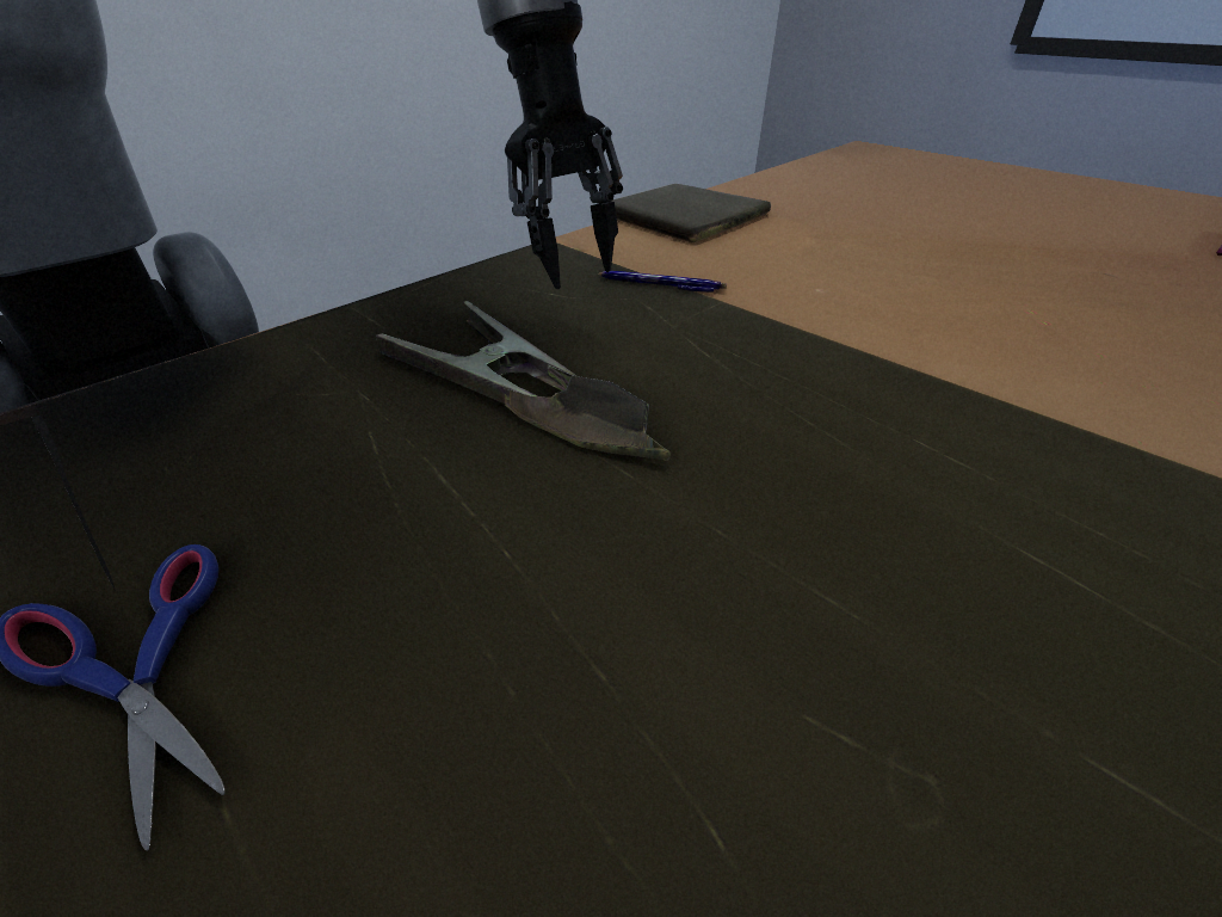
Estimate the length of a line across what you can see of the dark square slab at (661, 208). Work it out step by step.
Actual size ≈ 19.9 cm
Edge pixels: (615, 199), (742, 224)
Size in the image = sqrt((742 - 615)^2 + (224 - 199)^2) = 129 px
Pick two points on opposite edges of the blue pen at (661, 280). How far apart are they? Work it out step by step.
Actual size ≈ 15.0 cm
Edge pixels: (600, 275), (726, 287)
Size in the image = sqrt((726 - 600)^2 + (287 - 275)^2) = 127 px
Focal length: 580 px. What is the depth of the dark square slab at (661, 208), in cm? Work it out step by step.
Depth = focal length * actual size / size in the image = 580 * 19.9 / 129 = 89.5 cm
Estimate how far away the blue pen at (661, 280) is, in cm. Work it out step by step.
Depth = focal length * actual size / size in the image = 580 * 15.0 / 127 = 68.5 cm
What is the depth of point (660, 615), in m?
0.325
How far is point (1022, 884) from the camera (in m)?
0.228
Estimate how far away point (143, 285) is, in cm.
58.7
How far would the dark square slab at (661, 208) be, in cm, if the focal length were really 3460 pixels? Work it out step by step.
Depth = focal length * actual size / size in the image = 3460 * 19.9 / 129 = 533.8 cm
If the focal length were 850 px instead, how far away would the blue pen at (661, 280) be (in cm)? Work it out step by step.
Depth = focal length * actual size / size in the image = 850 * 15.0 / 127 = 100.4 cm
